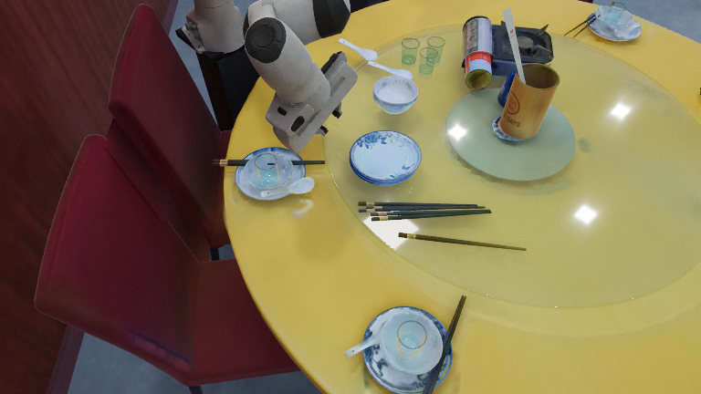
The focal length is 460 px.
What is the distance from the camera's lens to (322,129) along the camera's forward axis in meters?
0.949

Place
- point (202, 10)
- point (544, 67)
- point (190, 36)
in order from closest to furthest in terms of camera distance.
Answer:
point (544, 67)
point (202, 10)
point (190, 36)

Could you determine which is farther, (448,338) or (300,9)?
(448,338)

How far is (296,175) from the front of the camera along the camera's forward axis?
1109 mm

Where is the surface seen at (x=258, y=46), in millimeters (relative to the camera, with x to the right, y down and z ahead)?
(-139, -228, 699)

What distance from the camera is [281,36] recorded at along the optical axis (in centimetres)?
69.2

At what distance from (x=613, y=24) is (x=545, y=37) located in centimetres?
30.7

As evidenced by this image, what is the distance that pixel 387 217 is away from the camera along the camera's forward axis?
0.999 meters

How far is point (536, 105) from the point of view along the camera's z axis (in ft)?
3.486

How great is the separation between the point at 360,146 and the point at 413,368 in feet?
1.708

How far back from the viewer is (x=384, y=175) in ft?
3.439

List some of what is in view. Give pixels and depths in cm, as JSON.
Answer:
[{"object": "drinking glass", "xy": [408, 339], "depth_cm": 84.8}, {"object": "brown bamboo holder", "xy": [527, 124], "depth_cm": 111.0}]

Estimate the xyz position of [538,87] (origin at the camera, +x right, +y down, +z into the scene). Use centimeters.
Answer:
(46.1, -26.9, 112.6)

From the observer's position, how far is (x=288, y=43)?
0.697m

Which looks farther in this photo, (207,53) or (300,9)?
(207,53)

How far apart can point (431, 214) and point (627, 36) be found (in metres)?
1.014

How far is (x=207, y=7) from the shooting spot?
1.304 metres

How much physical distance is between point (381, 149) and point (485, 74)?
371 millimetres
